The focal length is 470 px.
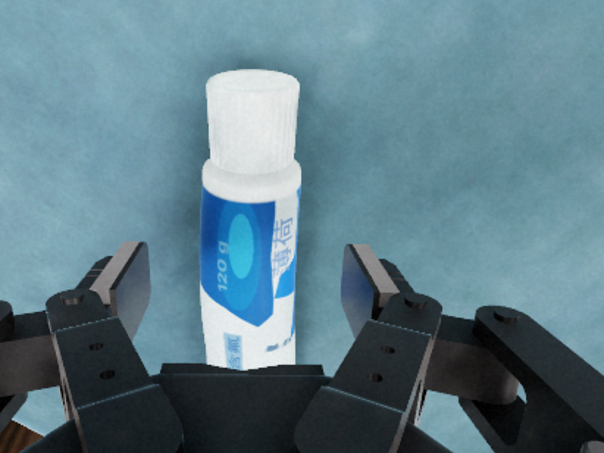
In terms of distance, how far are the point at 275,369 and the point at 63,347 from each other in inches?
1.53

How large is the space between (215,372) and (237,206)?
0.242ft

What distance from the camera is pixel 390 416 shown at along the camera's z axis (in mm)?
66

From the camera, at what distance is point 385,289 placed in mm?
123

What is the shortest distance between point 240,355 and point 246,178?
0.081 m

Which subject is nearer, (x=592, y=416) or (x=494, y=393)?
(x=592, y=416)

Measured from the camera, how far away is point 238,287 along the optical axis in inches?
6.75

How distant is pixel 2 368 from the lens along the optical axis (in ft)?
0.318

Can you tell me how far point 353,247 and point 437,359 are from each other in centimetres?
4.7

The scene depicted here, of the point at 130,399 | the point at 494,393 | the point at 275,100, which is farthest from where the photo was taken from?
the point at 275,100

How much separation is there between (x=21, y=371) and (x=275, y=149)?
0.092 meters

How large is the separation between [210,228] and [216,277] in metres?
0.021

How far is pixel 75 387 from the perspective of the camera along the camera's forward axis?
0.069 metres

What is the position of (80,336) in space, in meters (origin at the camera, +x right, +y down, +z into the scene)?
(-0.041, 0.020, 0.083)

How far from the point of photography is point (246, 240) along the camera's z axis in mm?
159

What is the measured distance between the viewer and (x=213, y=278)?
0.567 ft

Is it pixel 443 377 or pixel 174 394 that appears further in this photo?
pixel 443 377

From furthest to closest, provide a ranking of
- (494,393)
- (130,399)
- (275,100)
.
(275,100)
(494,393)
(130,399)

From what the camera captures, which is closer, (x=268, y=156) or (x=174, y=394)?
(x=174, y=394)

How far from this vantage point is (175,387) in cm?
8.0

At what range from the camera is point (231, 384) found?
82mm

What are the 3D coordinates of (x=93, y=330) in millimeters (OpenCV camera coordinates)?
(-40, 20, 85)

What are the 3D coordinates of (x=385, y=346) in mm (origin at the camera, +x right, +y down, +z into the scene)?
(15, 22, 87)
